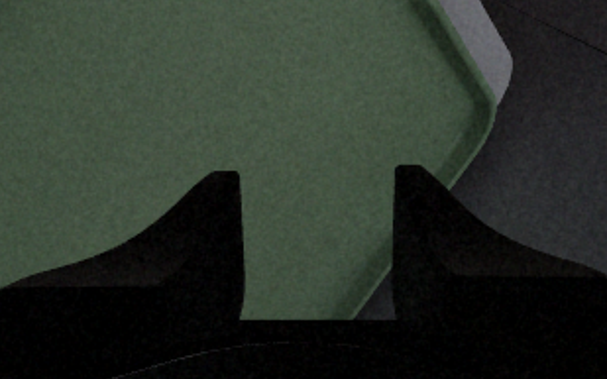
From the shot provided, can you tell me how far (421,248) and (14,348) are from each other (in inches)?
2.10

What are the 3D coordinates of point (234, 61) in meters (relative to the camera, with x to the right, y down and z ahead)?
(-0.031, -0.058, 0.392)

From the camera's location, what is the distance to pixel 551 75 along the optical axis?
0.63 meters

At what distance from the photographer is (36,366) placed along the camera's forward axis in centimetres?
9.7

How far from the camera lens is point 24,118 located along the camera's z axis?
33.0 centimetres

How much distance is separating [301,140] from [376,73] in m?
0.06

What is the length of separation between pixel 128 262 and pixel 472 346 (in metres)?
0.05

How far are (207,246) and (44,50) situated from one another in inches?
8.48

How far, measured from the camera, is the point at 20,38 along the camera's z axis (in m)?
0.31

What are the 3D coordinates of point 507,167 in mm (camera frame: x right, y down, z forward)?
(147, -16, 622)

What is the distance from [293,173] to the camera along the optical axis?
47.3cm

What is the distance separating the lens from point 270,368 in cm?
7.7

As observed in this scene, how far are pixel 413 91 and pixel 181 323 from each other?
0.42 metres

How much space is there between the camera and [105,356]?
0.311ft

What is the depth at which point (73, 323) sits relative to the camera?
0.10 m

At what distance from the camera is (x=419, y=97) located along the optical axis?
0.52m

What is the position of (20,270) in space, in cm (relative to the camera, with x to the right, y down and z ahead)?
(-11.8, 3.3, 37.1)
